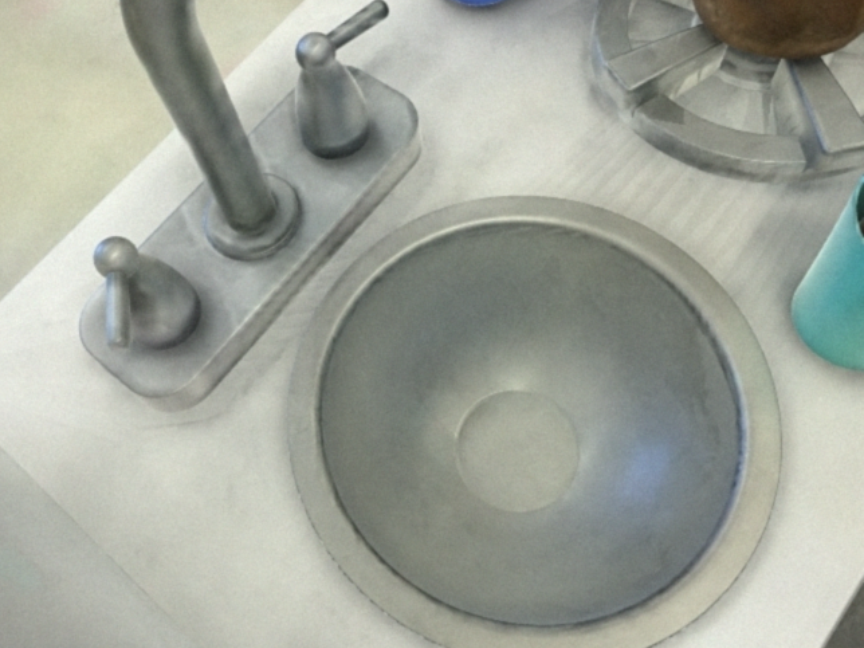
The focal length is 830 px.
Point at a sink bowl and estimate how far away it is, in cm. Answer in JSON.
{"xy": [447, 412], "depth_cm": 34.8}
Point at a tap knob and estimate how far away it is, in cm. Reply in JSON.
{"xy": [340, 136], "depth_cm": 31.0}
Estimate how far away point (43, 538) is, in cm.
23.6
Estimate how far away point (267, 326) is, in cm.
31.2
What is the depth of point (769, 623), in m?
0.25
